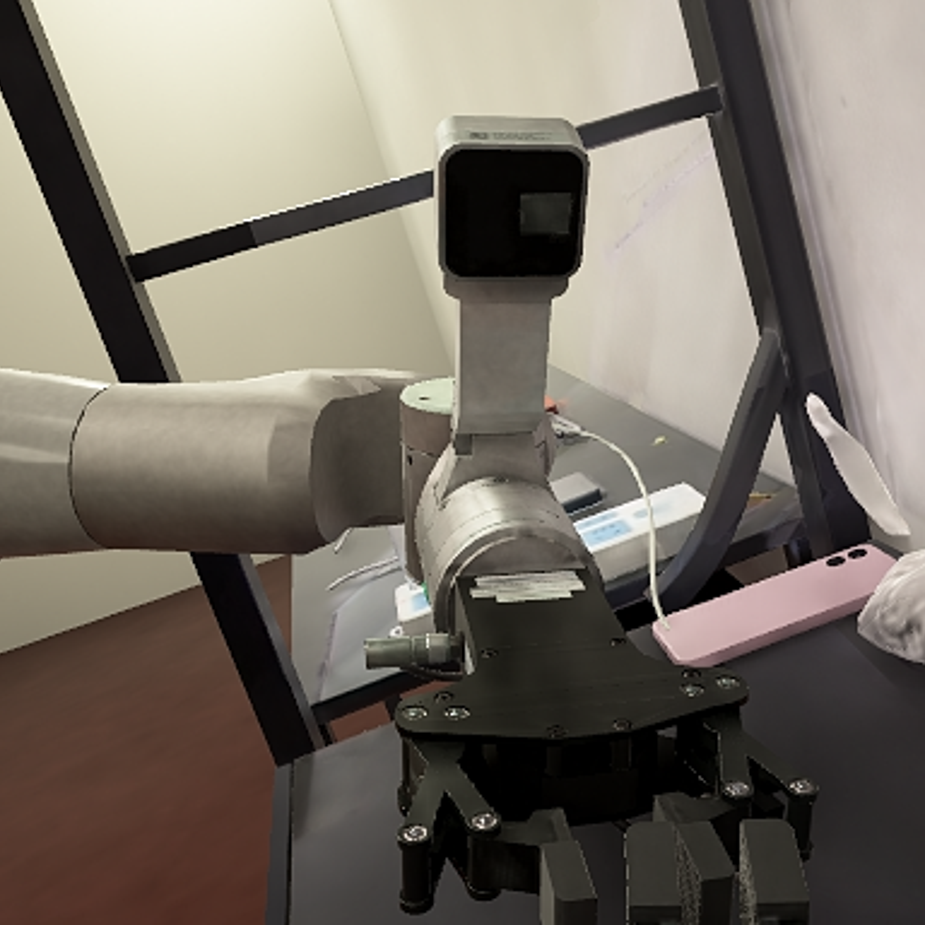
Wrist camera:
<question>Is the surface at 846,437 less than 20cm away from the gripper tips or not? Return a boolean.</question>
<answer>False</answer>
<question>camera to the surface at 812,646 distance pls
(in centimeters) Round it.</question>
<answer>60</answer>
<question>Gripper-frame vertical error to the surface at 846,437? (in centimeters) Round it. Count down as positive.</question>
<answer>4</answer>
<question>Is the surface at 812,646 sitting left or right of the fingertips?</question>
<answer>right</answer>
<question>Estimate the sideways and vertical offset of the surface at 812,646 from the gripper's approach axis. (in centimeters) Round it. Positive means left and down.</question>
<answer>[-10, 19]</answer>
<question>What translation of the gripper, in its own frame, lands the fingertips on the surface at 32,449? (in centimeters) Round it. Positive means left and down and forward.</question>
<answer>[26, 4, 28]</answer>
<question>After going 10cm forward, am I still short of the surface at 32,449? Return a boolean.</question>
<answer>True</answer>
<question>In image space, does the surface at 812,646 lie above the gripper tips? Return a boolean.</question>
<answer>True</answer>
